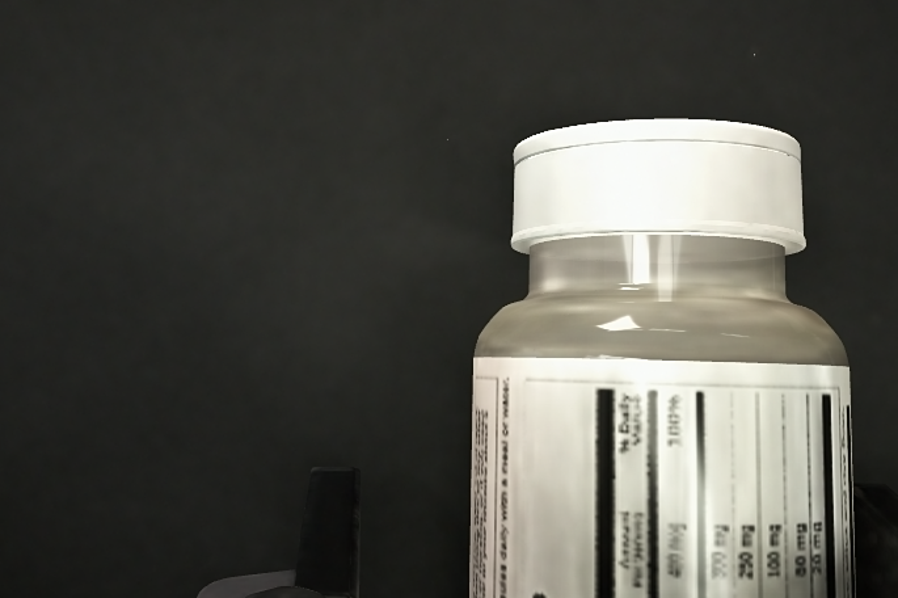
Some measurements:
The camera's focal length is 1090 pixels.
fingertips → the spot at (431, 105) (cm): 7.0
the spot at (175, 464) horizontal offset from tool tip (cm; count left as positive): +6.3
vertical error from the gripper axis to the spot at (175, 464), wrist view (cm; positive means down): -0.5
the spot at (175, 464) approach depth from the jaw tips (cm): 1.0
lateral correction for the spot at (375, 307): left
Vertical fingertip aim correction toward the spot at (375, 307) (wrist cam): up
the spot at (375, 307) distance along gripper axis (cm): 1.8
